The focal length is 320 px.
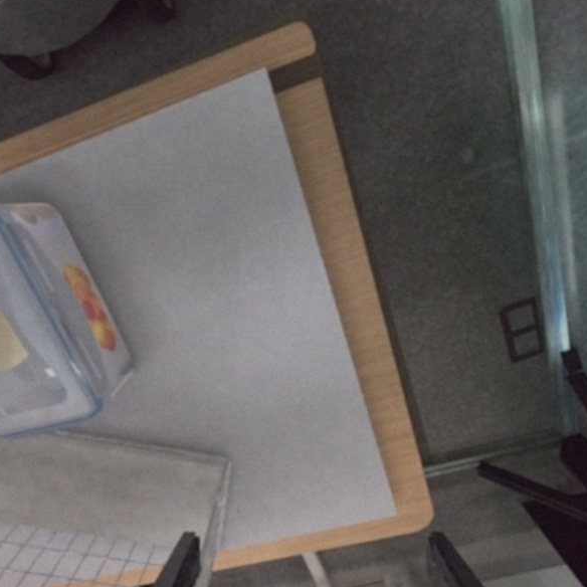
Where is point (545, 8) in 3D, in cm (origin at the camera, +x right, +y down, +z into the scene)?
(54.7, -61.8, 70.5)

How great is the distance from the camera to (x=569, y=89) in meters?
0.75

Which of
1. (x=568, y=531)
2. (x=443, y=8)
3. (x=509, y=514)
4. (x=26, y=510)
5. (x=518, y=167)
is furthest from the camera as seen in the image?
(x=509, y=514)

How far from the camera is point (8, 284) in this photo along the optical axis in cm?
24.0

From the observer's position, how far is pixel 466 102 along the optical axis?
0.77 m

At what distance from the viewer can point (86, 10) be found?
0.54 meters

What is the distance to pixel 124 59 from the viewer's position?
30.09 inches

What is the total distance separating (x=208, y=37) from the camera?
0.74 meters

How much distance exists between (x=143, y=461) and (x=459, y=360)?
0.92 metres

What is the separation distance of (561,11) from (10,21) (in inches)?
41.52

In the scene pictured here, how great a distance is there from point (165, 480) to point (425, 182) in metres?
0.83

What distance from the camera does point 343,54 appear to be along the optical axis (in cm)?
74.5

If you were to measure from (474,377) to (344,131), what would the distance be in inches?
32.22

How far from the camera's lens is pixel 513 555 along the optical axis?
1237mm

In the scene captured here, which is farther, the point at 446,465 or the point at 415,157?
the point at 446,465

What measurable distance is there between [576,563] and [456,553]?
4.742 ft

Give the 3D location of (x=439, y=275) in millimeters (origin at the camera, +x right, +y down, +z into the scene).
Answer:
(411, -49, 899)

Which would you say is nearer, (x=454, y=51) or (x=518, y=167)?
(x=454, y=51)

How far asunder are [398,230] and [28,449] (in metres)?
0.84

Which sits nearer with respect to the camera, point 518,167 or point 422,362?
point 518,167

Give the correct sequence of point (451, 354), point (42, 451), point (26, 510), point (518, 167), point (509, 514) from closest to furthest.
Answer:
point (42, 451) → point (26, 510) → point (518, 167) → point (451, 354) → point (509, 514)

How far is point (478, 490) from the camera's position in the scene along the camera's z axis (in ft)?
3.73

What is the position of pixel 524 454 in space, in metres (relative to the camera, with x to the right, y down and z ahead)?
(0.749, 0.522, 1.031)
